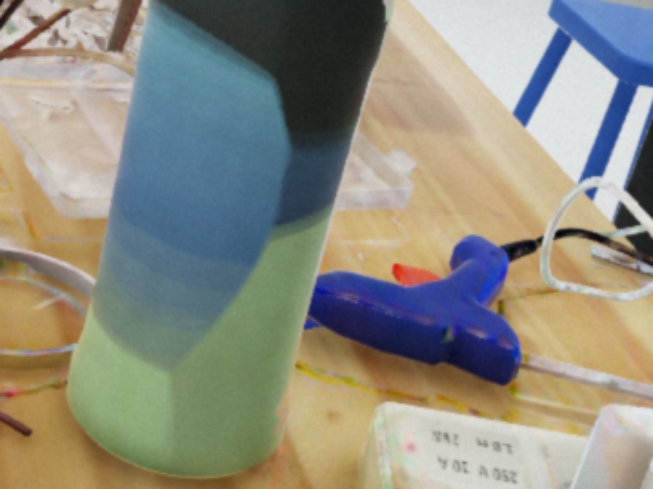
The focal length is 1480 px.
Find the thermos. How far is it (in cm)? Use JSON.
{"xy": [159, 380], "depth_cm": 49.2}
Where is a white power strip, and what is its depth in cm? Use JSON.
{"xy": [419, 460], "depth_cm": 50.2}
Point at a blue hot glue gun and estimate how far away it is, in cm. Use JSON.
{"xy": [364, 313], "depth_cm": 61.1}
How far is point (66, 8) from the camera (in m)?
0.556
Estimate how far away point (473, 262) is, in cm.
67.9
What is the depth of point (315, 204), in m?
0.484
